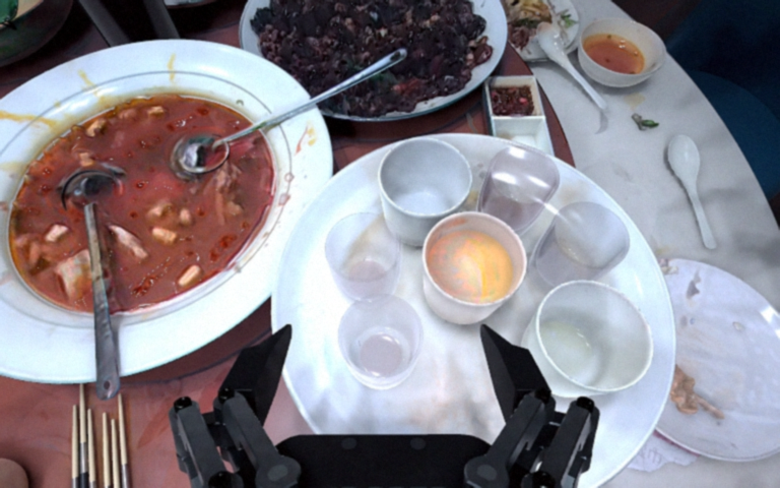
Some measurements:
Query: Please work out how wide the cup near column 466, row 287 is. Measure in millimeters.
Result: 72 millimeters
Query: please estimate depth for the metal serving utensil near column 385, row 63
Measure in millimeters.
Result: 437 millimeters
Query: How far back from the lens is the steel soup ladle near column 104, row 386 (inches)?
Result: 12.4 inches
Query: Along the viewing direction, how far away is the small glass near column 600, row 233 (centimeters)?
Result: 33.0 centimeters
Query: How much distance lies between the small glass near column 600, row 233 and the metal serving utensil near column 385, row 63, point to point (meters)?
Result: 0.268 meters
